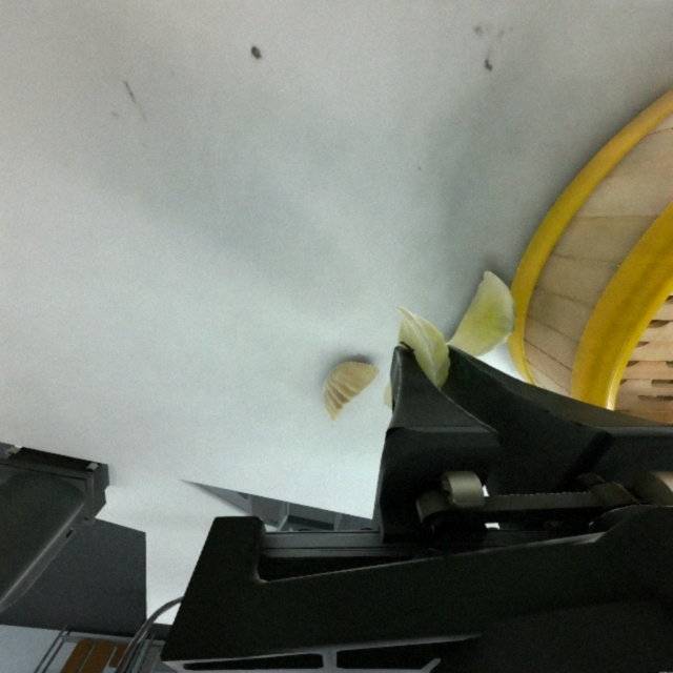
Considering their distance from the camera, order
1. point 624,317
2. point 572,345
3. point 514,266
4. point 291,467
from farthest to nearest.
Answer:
point 291,467
point 514,266
point 572,345
point 624,317

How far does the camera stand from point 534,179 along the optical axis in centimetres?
12.0

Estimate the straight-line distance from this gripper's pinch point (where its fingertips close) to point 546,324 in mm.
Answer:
75

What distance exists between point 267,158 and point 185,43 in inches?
1.94

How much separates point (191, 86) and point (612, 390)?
235 mm

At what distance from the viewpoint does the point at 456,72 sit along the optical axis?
10.2cm

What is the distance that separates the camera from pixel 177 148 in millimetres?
114

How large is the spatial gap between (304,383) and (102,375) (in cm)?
16.0

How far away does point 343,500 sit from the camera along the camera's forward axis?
0.873ft

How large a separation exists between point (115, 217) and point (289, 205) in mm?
99

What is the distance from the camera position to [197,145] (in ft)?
0.37

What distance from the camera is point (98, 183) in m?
0.12

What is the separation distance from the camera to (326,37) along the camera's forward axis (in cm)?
9.7

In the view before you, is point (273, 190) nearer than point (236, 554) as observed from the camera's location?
No

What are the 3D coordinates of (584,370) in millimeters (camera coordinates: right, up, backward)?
(118, -16, -108)

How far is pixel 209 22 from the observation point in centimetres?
9.5

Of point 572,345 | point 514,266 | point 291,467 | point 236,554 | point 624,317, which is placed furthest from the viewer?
point 291,467

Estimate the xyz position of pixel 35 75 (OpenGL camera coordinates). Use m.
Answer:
(-0.135, 0.117, -0.102)

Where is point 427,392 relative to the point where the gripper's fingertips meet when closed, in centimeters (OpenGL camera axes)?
(-1.6, -0.6, 4.7)

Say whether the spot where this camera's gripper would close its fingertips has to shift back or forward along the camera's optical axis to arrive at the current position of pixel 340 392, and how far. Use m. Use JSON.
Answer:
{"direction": "forward", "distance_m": 0.042}

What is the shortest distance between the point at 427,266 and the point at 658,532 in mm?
136

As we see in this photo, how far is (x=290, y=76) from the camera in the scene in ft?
0.34

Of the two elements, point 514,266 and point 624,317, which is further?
point 514,266

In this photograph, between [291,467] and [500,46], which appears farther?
[291,467]

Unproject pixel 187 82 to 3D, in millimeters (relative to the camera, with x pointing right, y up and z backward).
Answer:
(-68, 115, -103)

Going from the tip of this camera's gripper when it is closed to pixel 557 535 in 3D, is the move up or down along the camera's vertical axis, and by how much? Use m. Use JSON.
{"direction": "down", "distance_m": 0.033}

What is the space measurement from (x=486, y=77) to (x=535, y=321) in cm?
12.3
